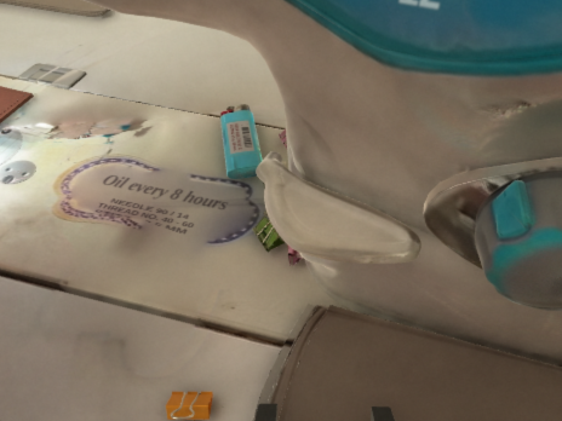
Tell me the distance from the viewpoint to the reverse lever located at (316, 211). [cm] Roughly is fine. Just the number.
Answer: 17
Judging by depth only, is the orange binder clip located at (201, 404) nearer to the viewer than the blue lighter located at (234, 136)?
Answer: Yes.
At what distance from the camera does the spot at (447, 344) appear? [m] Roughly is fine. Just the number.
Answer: 0.22
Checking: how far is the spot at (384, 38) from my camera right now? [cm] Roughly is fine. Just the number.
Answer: 11
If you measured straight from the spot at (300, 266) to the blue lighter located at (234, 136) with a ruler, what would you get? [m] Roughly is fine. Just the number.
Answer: 0.12
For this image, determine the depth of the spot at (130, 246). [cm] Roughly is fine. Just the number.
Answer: 27
